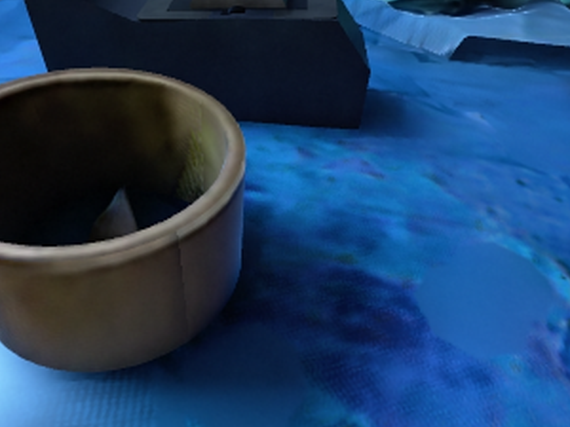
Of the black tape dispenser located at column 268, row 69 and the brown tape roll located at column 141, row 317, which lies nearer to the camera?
The brown tape roll.
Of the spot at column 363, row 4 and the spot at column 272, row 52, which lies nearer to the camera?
The spot at column 272, row 52.
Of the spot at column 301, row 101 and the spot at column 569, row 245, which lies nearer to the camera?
The spot at column 569, row 245.
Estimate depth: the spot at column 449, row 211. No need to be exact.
7 inches.
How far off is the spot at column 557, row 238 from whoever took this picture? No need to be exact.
7 inches.
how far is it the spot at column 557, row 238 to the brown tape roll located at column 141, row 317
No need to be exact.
6 inches.
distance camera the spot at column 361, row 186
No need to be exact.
7 inches.
